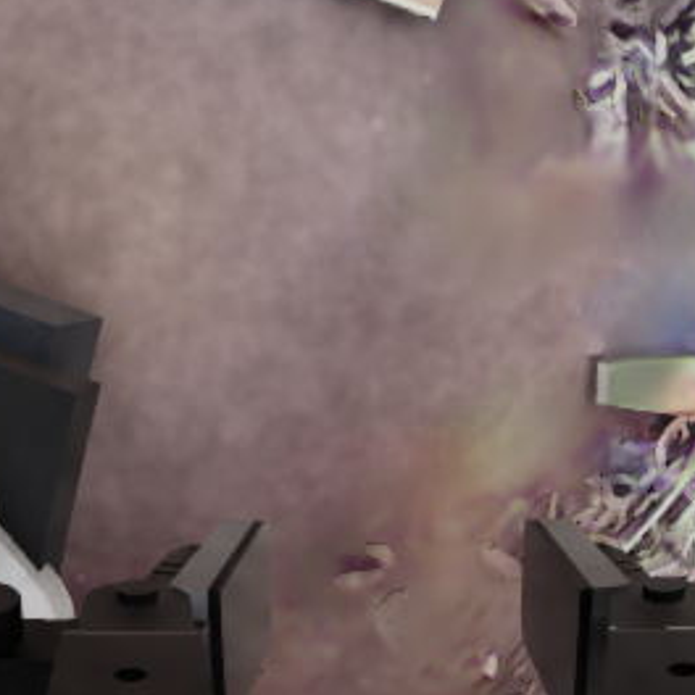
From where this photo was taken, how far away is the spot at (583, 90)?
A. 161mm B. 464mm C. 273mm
C
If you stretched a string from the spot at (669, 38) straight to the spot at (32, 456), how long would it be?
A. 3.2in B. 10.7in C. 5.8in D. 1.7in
B
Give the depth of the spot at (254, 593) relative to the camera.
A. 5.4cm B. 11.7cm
B
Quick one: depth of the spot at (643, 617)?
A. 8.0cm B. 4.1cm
A
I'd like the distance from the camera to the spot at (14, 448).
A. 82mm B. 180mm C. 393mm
B
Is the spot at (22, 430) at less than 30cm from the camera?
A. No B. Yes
B
